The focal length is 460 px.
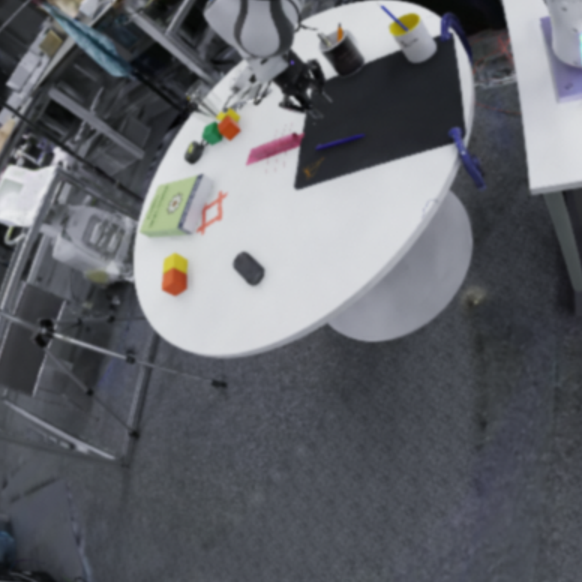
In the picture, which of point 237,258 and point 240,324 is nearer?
point 240,324

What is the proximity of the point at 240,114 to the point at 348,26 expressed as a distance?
44.8cm

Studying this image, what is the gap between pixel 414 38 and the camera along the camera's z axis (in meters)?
0.902

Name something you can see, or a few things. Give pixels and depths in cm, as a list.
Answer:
- white cup (417,48): 92.7 cm
- black mat (402,128): 92.2 cm
- green book (180,204): 131.0 cm

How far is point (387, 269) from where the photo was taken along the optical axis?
2.745 feet

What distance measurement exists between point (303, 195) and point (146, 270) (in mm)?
613

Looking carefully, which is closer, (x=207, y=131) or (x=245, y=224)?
(x=245, y=224)

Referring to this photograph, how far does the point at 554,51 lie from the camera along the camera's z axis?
0.679 meters

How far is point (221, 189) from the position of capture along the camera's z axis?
4.208 ft

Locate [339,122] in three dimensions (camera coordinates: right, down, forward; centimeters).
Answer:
(11.7, -41.3, 106.3)

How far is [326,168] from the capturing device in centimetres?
102.7

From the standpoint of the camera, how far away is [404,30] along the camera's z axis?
37.72 inches

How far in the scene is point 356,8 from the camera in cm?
124.8

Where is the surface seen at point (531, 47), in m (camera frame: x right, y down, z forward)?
(0.488, -0.495, 0.747)

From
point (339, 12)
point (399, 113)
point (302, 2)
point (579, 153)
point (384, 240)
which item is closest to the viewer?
point (579, 153)

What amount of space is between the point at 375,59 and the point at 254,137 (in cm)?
42.0

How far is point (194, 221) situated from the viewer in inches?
50.48
